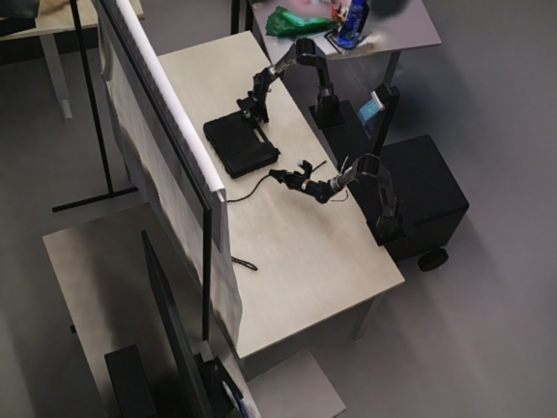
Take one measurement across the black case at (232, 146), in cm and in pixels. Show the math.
Physical size ≈ 22.2 cm
Opposite edges: (217, 156), (261, 129)
Size in pixels = √((261 - 217)² + (156 - 129)²) = 52 px
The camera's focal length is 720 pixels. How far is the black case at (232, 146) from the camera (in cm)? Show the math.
Distance from the camera = focal length × physical size / size in pixels = 720 × 22.2 / 52 = 307.4 cm
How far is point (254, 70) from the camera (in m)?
3.229
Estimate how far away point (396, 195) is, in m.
3.019
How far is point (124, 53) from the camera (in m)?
2.153
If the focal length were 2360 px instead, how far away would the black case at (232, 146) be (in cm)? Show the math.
Distance from the camera = focal length × physical size / size in pixels = 2360 × 22.2 / 52 = 1007.5 cm
